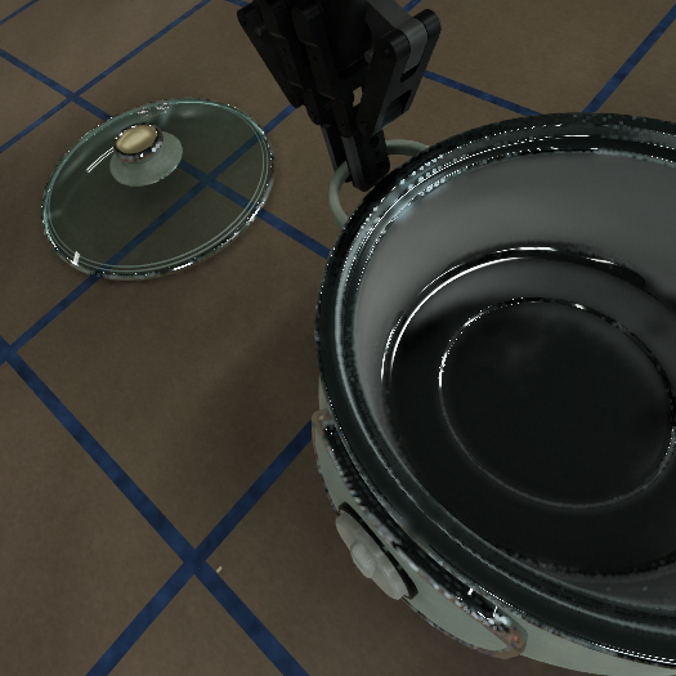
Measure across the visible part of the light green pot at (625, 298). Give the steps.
True size: about 23.9 cm
Edge pixels: (612, 675), (668, 121)
Size in the image = sqrt((668 - 612)^2 + (675 - 121)^2) = 557 px
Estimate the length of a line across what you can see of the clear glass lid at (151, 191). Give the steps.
True size: about 23.7 cm
Edge pixels: (49, 243), (267, 134)
Size in the image = sqrt((267 - 49)^2 + (243 - 134)^2) = 244 px
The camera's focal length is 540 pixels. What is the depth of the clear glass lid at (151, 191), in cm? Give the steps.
Depth = focal length * true size / size in the image = 540 * 23.7 / 244 = 52.5 cm
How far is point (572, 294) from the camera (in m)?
0.318
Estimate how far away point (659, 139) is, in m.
0.265
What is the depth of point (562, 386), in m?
0.292
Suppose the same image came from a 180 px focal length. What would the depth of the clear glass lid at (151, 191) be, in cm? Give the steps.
Depth = focal length * true size / size in the image = 180 * 23.7 / 244 = 17.5 cm
